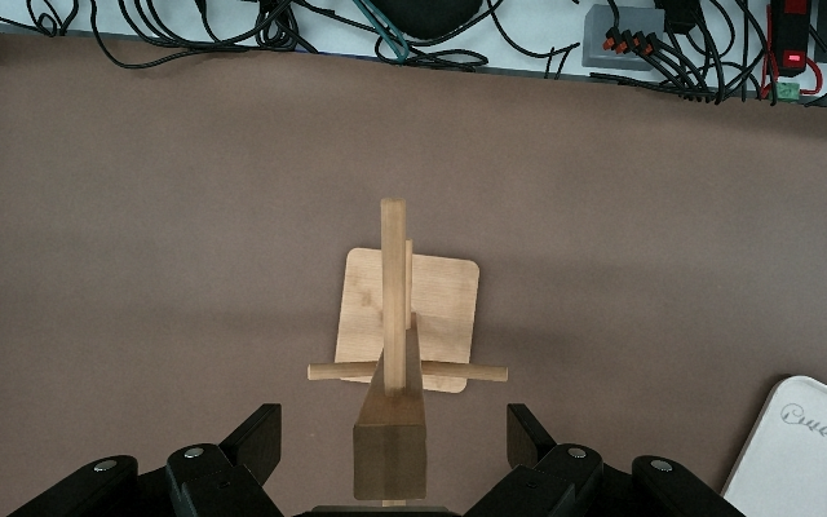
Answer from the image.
In image space, the end effector points at the spot at column 327, row 216 after moving up.
Compared with the jaws, the spot at column 327, row 216 is off to the left.
The lateral correction needed for the wooden cup rack at pixel column 425, row 319 is to the right.
With respect to the gripper tips, the lateral displacement of the spot at column 319, row 485 is 11 centimetres left.
In the tool frame, the up-or-down offset from the tool line to the spot at column 213, row 159 is 20 centimetres up.
For the arm to point straight at the spot at column 319, row 485, its up/down shift in the gripper's own frame is 21 centimetres down.
Looking down the gripper's axis, the fingertips are behind the spot at column 213, row 159 by 31 centimetres.
Centering the tool tip on the spot at column 213, row 159 calls for a sideways translation of 24 centimetres left.
